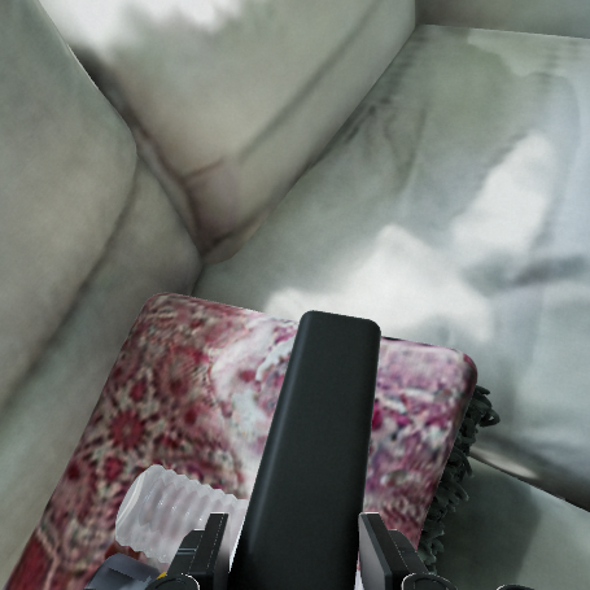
Find the distance between the black rectangular block at (317, 431) and the camera. I need it in centimeters.
Answer:
14.5 cm.
Is the spot at pixel (192, 388) less than 60 cm from the camera? Yes or no?
Answer:
Yes.
Compute the depth of the spot at pixel (86, 91) in camera coordinates. I need it in centimeters.
Answer:
36.6 cm.
From this vantage point, how far off is the spot at pixel (295, 566), in centimeters?
Answer:
11.7 cm.
Find the depth of the spot at pixel (197, 477). I need it in centimeters.
Answer:
33.3 cm.
How much distance separates the camera from the spot at pixel (230, 428), in centimeters?
Answer:
32.6 cm.
is the camera less than 30 cm away from the spot at pixel (366, 541)
Yes or no?
Answer:
Yes.
Distance of the spot at pixel (326, 384) from the lens, in centimeters?
Answer:
15.8 cm.
